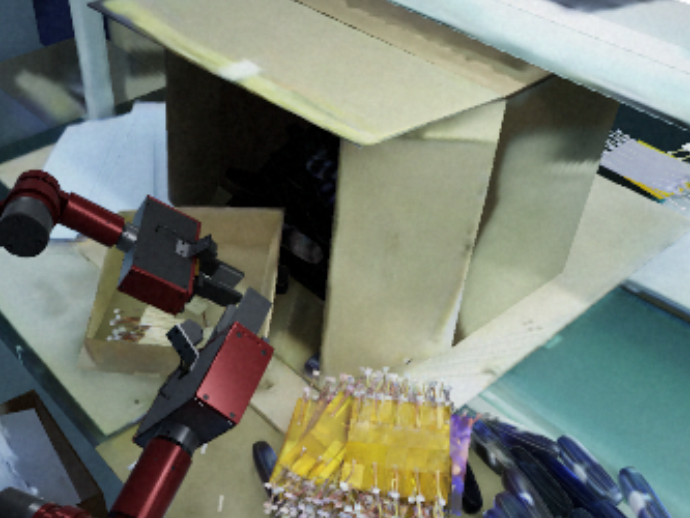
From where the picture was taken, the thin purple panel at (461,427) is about 97 centimeters away.
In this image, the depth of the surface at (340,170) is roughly 87 centimeters.
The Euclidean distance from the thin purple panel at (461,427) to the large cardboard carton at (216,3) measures 62 centimeters.
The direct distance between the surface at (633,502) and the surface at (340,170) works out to 52 centimeters.
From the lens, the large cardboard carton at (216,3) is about 108 centimeters away.
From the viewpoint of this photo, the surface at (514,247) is 113 centimeters away.
